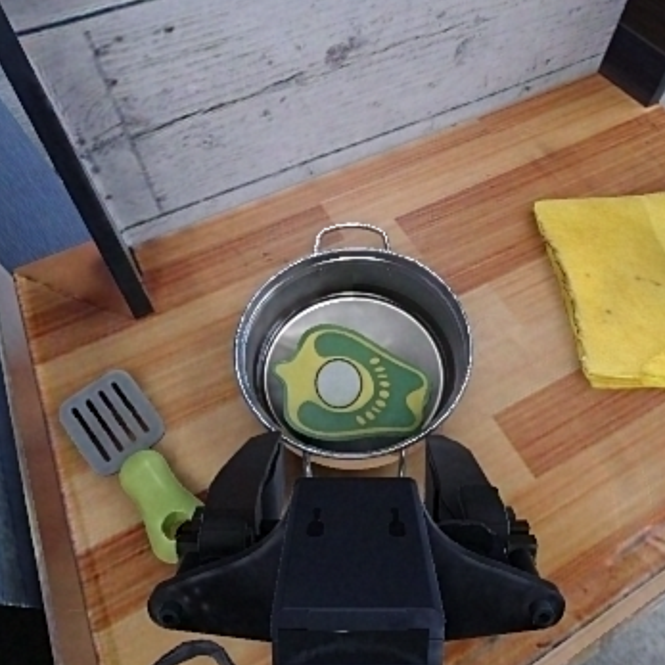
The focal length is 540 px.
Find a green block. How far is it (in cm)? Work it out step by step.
Pixel: (340, 384)
Endpoints: (279, 382), (431, 382)
Size in the image = 431 - 279 = 152 px
Real size ~ 6.3 cm
Distance from the camera = focal length * real size / size in the image = 540 * 6.3 / 152 = 22.4 cm
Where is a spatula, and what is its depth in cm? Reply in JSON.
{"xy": [148, 464], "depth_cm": 21.5}
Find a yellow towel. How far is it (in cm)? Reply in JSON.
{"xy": [650, 317], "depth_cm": 26.2}
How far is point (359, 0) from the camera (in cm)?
25.0
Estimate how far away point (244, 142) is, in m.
0.280
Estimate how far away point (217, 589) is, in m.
0.131
